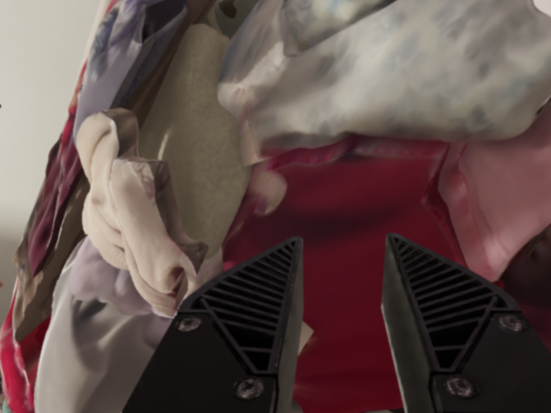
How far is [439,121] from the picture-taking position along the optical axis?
23.6 centimetres

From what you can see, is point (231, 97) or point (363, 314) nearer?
point (363, 314)

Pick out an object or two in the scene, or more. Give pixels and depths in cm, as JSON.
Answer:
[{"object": "cream garment", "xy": [120, 192], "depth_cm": 22.8}, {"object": "pale floral cloth", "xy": [480, 64], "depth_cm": 23.3}]

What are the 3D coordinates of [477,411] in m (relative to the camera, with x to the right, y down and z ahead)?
(0.032, 0.033, 0.070)

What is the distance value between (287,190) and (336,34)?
0.10 meters

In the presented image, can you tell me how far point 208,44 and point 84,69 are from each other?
88 mm

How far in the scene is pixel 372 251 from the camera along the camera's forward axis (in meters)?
0.25

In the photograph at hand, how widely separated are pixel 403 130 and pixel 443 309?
163mm

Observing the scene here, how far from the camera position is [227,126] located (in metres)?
0.27

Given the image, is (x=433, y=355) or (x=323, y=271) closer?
(x=433, y=355)

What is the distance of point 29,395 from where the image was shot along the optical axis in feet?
1.13

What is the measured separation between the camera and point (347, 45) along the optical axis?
0.27m

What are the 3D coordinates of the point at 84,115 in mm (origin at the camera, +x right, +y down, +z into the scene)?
(-116, -56, 301)

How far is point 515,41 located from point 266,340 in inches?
8.77

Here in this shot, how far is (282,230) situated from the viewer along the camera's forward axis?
0.836 feet

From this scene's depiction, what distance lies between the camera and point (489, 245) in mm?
239

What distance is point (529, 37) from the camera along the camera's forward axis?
0.23 m

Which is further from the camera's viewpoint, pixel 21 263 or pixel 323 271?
pixel 21 263
